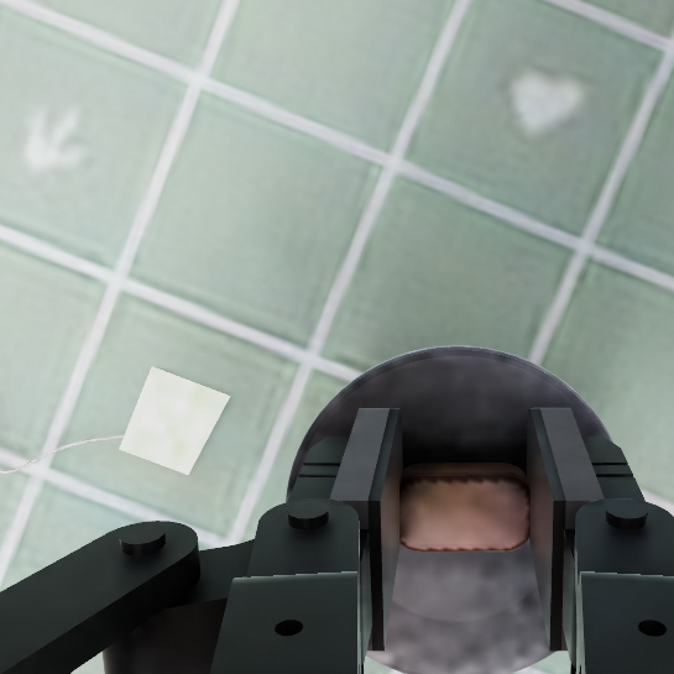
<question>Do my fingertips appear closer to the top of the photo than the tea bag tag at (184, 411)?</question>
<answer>No</answer>
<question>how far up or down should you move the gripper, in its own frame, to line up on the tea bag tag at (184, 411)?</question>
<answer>Down: 0.6 in</answer>
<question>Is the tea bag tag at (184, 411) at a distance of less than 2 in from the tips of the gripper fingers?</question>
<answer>No</answer>
